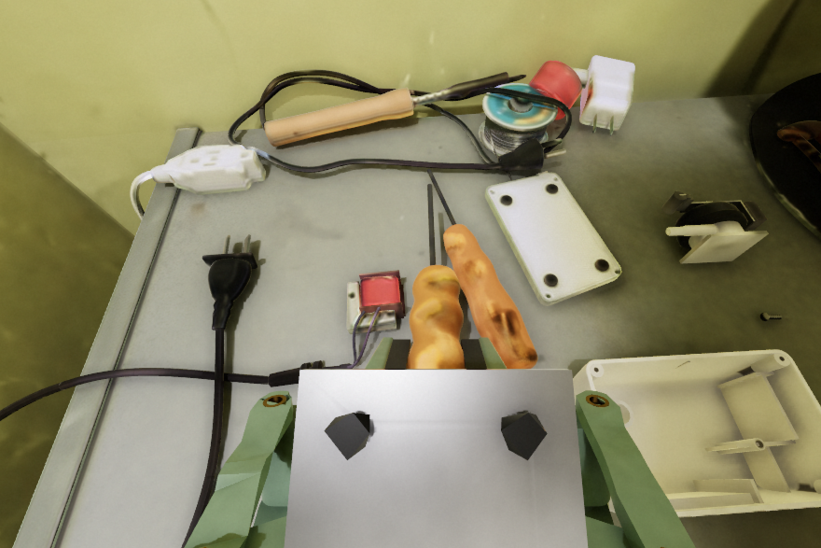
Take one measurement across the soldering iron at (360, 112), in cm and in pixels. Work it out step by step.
Physical size: about 19.5 cm
Edge pixels: (266, 136), (508, 76)
Size in pixels = sqrt((508 - 266)^2 + (136 - 76)^2) = 249 px
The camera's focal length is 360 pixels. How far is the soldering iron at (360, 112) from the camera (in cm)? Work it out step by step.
Distance from the camera = focal length * physical size / size in pixels = 360 * 19.5 / 249 = 28.2 cm
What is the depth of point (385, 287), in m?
0.200
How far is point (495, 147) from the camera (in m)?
0.285
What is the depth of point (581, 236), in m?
0.235
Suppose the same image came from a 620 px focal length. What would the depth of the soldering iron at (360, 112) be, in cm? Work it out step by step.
Distance from the camera = focal length * physical size / size in pixels = 620 * 19.5 / 249 = 48.6 cm
